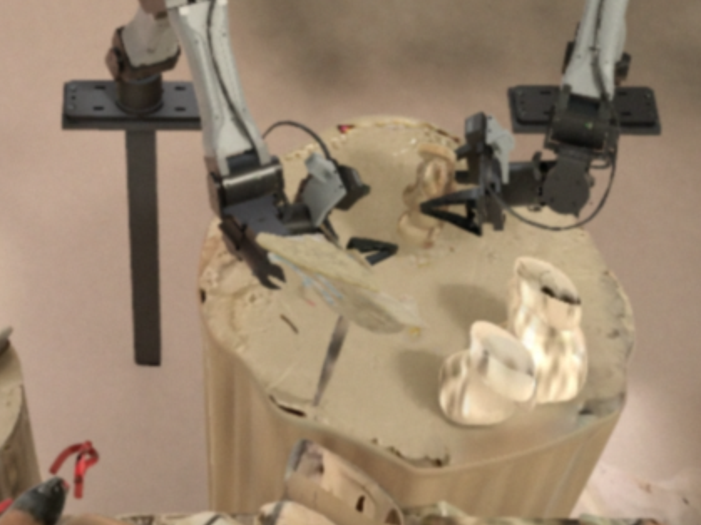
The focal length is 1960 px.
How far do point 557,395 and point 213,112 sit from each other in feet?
1.810

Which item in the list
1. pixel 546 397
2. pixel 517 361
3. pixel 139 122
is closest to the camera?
pixel 517 361

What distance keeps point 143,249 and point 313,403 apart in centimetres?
60.5

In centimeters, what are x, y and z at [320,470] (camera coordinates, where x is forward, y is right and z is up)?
(234.1, -3.6, -24.9)

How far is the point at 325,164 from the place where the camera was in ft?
7.716

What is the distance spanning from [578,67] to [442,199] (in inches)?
9.05

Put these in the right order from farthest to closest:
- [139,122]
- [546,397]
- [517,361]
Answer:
[139,122] > [546,397] > [517,361]

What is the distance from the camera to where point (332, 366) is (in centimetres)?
226.9

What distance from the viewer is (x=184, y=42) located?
230.3 centimetres

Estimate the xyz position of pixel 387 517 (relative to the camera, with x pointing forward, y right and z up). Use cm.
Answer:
(233.2, 4.4, -30.5)

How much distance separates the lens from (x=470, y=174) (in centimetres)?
246.4

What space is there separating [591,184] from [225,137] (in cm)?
44.8

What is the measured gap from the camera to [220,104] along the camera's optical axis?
2299 mm

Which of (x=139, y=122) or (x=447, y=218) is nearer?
(x=447, y=218)

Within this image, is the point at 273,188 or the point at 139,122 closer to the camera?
the point at 273,188

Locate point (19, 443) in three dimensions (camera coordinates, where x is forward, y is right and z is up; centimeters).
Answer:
(248.9, -42.0, -23.0)

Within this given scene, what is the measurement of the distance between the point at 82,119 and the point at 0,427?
0.480 metres

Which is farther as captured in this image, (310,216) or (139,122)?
(139,122)

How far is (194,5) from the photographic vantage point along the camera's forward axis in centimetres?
228.0

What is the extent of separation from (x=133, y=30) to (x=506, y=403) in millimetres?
686

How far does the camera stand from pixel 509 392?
2263 millimetres

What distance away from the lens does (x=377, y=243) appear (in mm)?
2402

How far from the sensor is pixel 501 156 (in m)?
2.362
